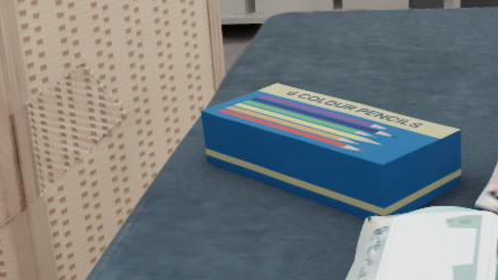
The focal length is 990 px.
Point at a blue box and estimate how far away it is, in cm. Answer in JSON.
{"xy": [341, 173], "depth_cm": 77.9}
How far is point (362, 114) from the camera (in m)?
0.851
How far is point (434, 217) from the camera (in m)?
0.637
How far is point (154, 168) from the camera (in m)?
1.758
